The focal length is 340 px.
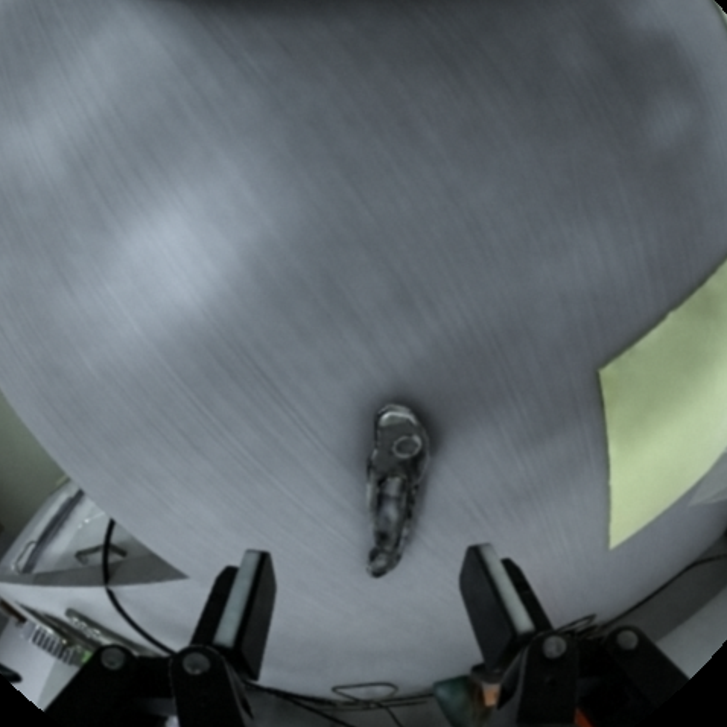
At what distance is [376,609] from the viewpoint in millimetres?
216

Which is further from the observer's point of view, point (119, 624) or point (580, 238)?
point (119, 624)

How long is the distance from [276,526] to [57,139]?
8.32 inches

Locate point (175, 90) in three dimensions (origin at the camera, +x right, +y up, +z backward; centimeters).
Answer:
(-6.3, 9.0, -7.4)

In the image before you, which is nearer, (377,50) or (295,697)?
(377,50)

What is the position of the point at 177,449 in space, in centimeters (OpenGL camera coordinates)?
(-8.6, -4.2, -13.8)

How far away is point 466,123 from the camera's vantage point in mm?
85

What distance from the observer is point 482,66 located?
0.247 ft

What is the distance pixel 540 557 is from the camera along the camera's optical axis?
19.7 centimetres

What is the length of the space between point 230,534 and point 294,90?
0.691 feet

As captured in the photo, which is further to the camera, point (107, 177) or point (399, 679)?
point (399, 679)

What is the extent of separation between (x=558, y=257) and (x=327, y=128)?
9.2 centimetres

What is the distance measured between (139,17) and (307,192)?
106 mm

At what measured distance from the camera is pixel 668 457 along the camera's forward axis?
0.530 ft

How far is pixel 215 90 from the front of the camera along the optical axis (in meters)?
0.08

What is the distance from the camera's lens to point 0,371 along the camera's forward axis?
0.390 ft

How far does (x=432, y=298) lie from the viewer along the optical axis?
4.37 inches
